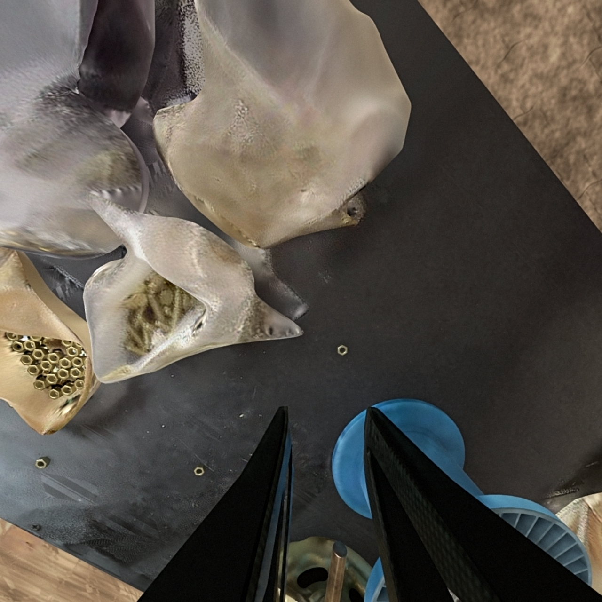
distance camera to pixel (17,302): 14.6 cm
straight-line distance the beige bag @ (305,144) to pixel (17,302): 20.7 cm
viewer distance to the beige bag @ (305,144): 12.1 cm
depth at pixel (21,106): 9.5 cm
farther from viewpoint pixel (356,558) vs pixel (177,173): pixel (356,558)
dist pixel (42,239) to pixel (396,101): 21.2 cm
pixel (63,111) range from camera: 10.1 cm
